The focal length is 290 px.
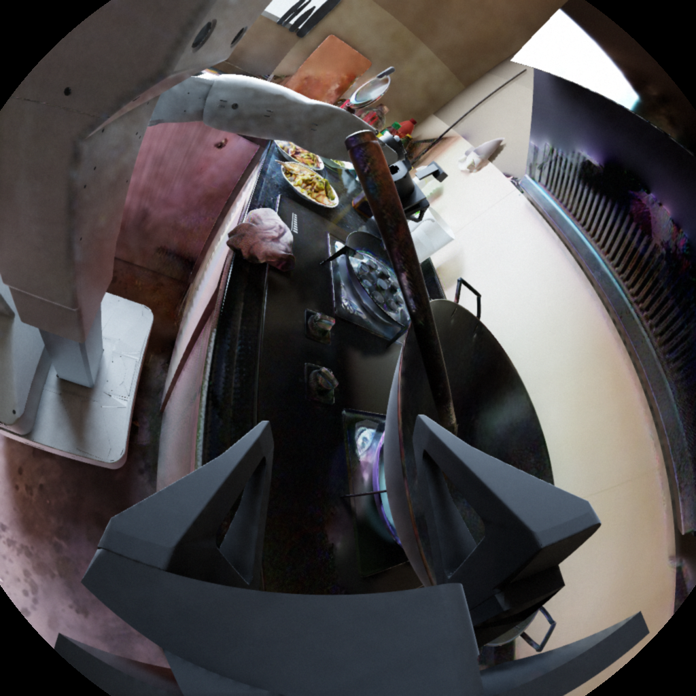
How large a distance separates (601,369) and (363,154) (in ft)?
1.92

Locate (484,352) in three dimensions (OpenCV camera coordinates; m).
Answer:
(0.228, 0.007, 0.448)

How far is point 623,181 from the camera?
278mm

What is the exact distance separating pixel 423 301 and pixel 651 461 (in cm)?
55.7

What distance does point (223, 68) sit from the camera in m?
0.76

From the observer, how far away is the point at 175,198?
803 mm

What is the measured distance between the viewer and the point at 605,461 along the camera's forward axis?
0.37 metres

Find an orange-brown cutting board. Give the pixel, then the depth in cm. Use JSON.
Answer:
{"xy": [334, 79], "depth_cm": 87.2}

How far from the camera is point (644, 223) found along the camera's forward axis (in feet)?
0.88

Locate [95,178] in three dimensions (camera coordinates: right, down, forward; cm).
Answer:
(-26.5, -17.8, 18.4)

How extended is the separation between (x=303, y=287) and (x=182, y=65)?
0.37 metres

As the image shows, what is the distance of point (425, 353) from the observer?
0.855 ft

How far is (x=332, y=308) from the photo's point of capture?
0.49 m

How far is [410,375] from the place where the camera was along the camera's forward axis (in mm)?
355

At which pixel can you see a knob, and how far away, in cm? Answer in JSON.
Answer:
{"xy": [325, 378], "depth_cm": 37.4}

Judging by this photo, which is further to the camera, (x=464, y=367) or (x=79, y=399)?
(x=79, y=399)

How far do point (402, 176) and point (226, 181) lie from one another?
64.1 cm

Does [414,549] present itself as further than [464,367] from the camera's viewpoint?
No

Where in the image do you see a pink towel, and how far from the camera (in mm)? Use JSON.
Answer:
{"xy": [264, 238], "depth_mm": 425}

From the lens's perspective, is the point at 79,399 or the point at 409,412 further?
the point at 79,399
